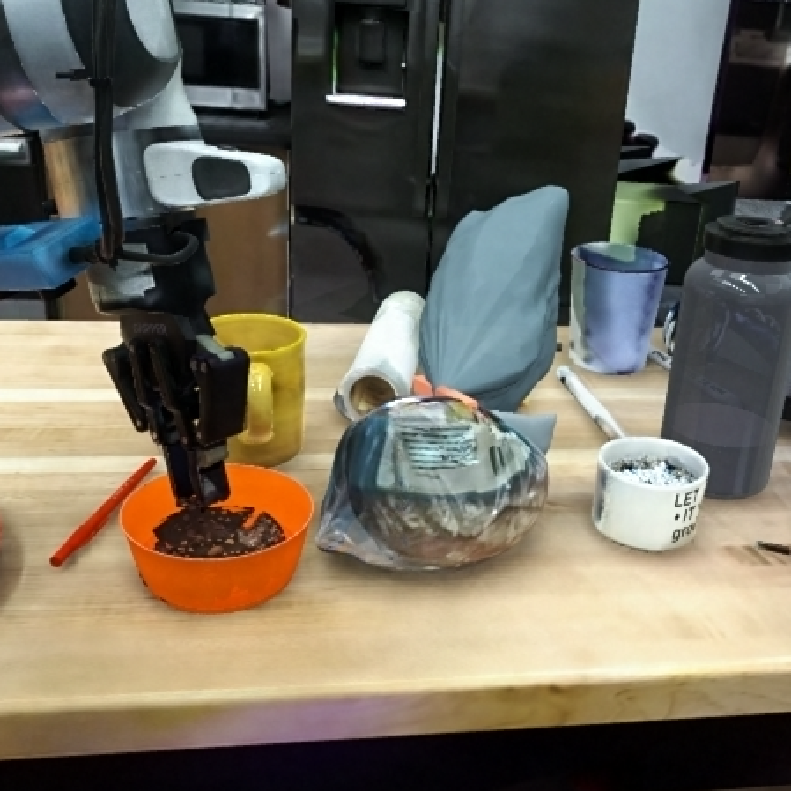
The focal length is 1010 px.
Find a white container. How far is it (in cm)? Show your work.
Pixel: (650, 474)
Opposite edges: (595, 488), (702, 499)
Size in the image = √((702 - 595)² + (499 - 488)²) = 108 px
Physical size ≈ 7.6 cm
Depth = focal length × physical size / size in the image = 1010 × 7.6 / 108 = 71.1 cm
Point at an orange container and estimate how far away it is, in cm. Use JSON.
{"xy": [280, 490], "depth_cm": 69.2}
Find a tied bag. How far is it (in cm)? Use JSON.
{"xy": [460, 478], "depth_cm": 62.4}
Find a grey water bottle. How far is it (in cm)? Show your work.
Pixel: (712, 411)
Opposite edges: (712, 498), (748, 261)
Size in the image = √((748 - 712)² + (498 - 261)²) = 240 px
Physical size ≈ 18.7 cm
Depth = focal length × physical size / size in the image = 1010 × 18.7 / 240 = 78.7 cm
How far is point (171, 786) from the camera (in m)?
0.601
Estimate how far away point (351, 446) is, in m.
0.657
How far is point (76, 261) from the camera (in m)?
0.489
